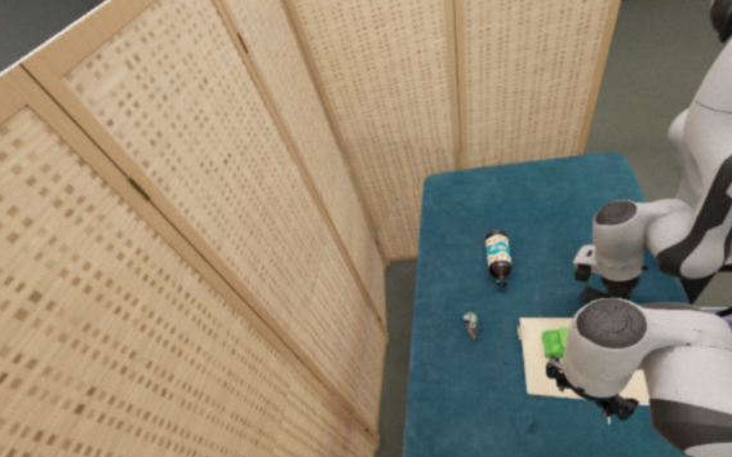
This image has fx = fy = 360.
[request] Less than 3000 mm between the lens and the dark brown bottle @ (495, 244)?
Options: No | Yes
[reply] Yes
[request] Which one is deeper in the image, the point at (151, 313) or the point at (372, 270)?
Options: the point at (151, 313) | the point at (372, 270)
[reply] the point at (372, 270)
[request] Estimate the camera's range to the point at (112, 182).
Options: 835 mm | 483 mm
[reply] 483 mm
[request] What depth does the camera see the point at (45, 199) at?
Options: 202 mm | 404 mm | 101 mm
[reply] 404 mm
[request] Distance from the dark brown bottle @ (495, 244) to the point at (372, 270)?
Options: 782 mm | 445 mm
[reply] 782 mm
[request] Tell me the distance from the camera to the point at (111, 378).
Options: 857 mm | 457 mm | 1607 mm | 244 mm
[reply] 457 mm
[request] Could you check which is nearer to the camera, the point at (342, 121) or the point at (190, 336)?
Options: the point at (342, 121) | the point at (190, 336)
[reply] the point at (190, 336)
